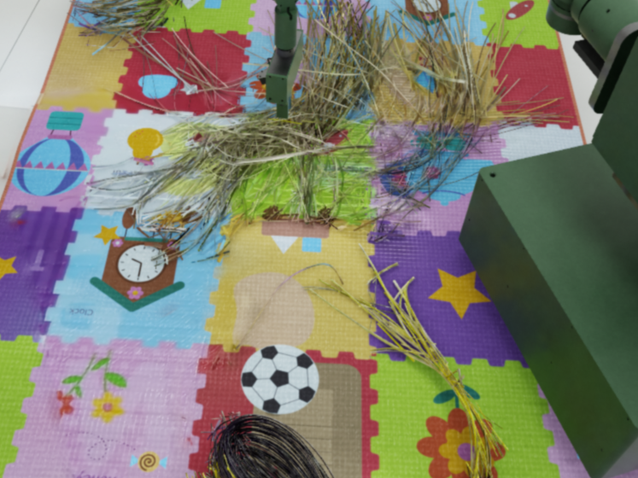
Depth of pixel x=182, y=452 from the viewer?
A) 1.3 m
B) 2.5 m
C) 4.7 m
A
From where this photo was taken, how far away is pixel x=280, y=229?
A) 1.6 m
B) 3.3 m
A
Could you estimate how far pixel x=345, y=314 is from the camera?
A) 5.6 m
B) 3.6 m
C) 2.3 m
D) 1.5 m
D
So how far away from us is pixel x=94, y=184 in this picture?
A) 6.0 m
B) 11.6 m
C) 1.6 m
D) 3.1 m
C
